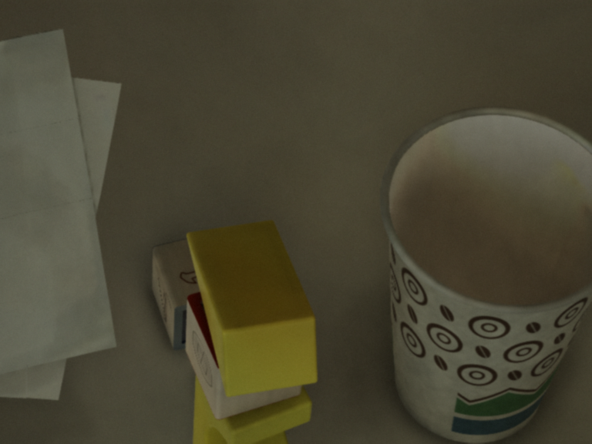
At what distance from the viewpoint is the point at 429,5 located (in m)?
1.021

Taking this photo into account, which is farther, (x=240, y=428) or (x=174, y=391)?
(x=174, y=391)

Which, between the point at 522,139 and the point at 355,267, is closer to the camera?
the point at 522,139

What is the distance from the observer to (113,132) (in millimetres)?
968

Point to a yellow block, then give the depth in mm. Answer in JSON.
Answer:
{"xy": [264, 290], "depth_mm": 720}

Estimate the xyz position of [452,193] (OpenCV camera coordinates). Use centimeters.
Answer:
(5.8, -1.1, 86.6)

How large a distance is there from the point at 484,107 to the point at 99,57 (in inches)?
8.60

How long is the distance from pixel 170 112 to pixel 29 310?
183 millimetres

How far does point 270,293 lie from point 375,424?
0.608 feet

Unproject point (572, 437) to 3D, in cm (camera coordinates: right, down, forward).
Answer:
(10.6, 8.3, 89.2)

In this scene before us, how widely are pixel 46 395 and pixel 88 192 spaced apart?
0.265 feet

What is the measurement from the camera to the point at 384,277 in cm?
93.2

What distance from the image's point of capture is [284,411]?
749 millimetres

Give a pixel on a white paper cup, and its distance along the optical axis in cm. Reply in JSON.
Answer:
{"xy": [468, 321], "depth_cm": 80.4}

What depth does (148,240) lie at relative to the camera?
936 mm

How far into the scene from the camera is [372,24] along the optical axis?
1012 millimetres

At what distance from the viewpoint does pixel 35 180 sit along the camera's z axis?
79.6 centimetres

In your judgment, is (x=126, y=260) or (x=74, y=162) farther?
(x=126, y=260)

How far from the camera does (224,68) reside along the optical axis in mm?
992
